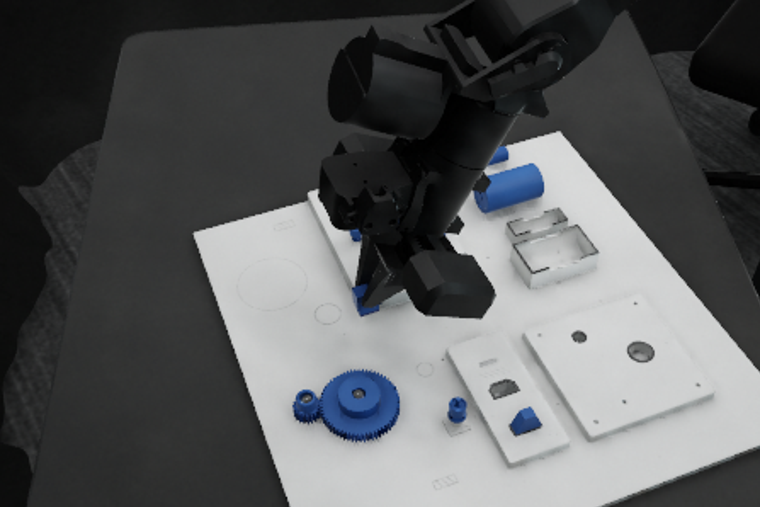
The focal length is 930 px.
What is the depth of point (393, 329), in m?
0.781
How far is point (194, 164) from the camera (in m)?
0.941
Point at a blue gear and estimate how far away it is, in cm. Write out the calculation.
Position in the image: (306, 414)
Edge pixels: (306, 389), (306, 421)
Size in the image = 421 − 389 = 32 px
True size ≈ 2.5 cm
Depth = focal length × true size / size in the image = 930 × 2.5 / 32 = 72.7 cm
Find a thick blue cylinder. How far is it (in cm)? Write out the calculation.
Position in the image: (517, 189)
Edge pixels: (474, 198), (542, 178)
Size in the image = √((542 − 474)² + (198 − 178)²) = 71 px
True size ≈ 6.5 cm
Depth = focal length × true size / size in the image = 930 × 6.5 / 71 = 85.1 cm
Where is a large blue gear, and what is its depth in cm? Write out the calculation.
Position in the image: (340, 407)
Edge pixels: (319, 405), (399, 405)
Size in the image = 399 − 319 = 80 px
True size ≈ 6.2 cm
Depth = focal length × true size / size in the image = 930 × 6.2 / 80 = 72.1 cm
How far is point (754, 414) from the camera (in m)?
0.714
